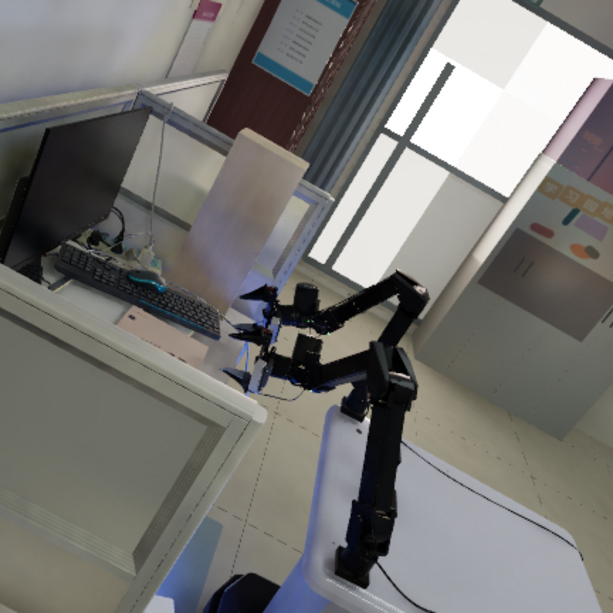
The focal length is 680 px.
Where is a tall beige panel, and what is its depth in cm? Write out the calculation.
Position in the image: (227, 244)
Opposite edges: (203, 203), (268, 239)
Apparent span = √((268 − 203)² + (239 − 203)²) = 74 px
Real span ≈ 20.5 cm
Distance = focal length × real span ÷ apparent span = 680 × 20.5 ÷ 74 = 188.4 cm
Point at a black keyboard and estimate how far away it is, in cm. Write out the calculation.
Position in the image: (87, 268)
Opposite edges: (57, 255), (219, 326)
Apparent span = √((219 − 57)² + (326 − 255)²) = 177 px
Real span ≈ 44.4 cm
Distance = focal length × real span ÷ apparent span = 680 × 44.4 ÷ 177 = 170.6 cm
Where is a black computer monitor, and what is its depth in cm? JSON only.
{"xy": [68, 152], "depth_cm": 134.1}
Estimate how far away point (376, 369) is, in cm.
131.6
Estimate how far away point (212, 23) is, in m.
2.485
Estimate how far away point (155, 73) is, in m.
2.161
